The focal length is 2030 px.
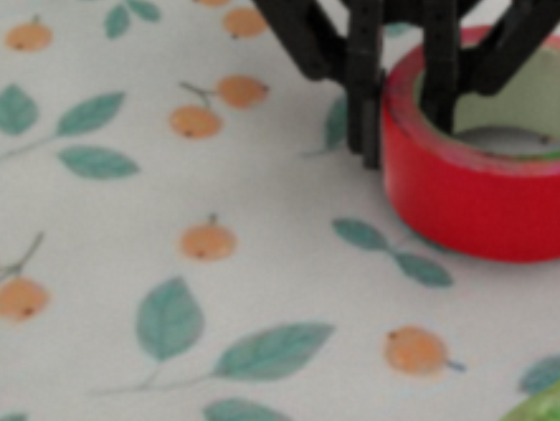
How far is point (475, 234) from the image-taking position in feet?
2.56

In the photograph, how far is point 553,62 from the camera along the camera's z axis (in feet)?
2.71

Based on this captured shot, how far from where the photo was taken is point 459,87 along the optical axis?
792 millimetres

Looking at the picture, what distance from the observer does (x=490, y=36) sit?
79.2 cm

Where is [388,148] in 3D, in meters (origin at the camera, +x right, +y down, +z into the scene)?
(0.043, -0.025, 0.800)

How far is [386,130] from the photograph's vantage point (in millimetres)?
800

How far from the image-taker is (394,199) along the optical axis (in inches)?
31.82

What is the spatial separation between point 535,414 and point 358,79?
0.19 m

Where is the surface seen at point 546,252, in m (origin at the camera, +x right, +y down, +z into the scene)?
(0.103, 0.016, 0.784)

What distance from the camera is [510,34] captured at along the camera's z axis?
766 millimetres

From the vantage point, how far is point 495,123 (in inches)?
33.63
